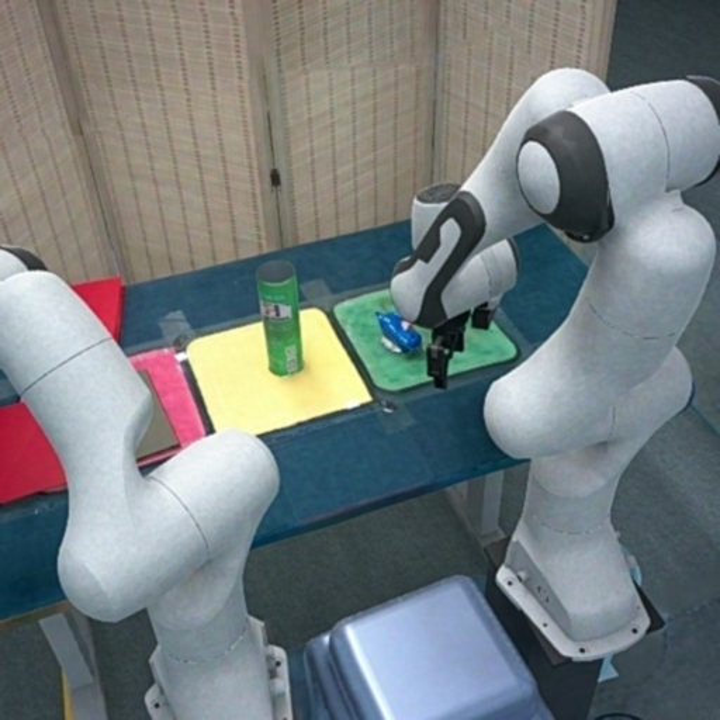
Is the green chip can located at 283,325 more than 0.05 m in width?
Yes
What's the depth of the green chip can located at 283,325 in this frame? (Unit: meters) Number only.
1.51
